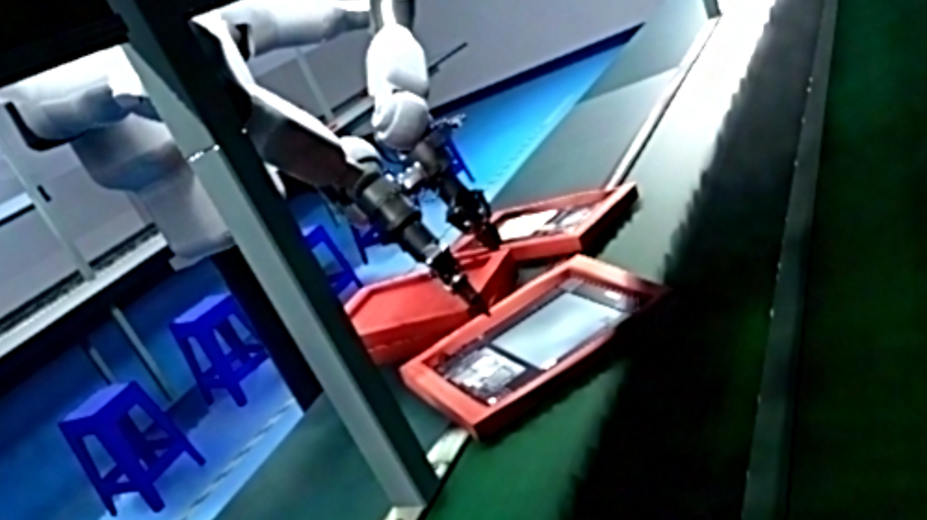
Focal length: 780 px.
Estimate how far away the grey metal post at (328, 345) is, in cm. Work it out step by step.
Actual size ≈ 43.0 cm
Edges: (217, 146), (418, 506)
Apparent size = √((418 − 217)² + (506 − 146)²) = 412 px
Distance from the camera = focal length × actual size / apparent size = 780 × 43.0 / 412 = 81.4 cm
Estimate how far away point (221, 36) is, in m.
1.316
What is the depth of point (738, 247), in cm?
109.9
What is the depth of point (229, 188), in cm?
71.5
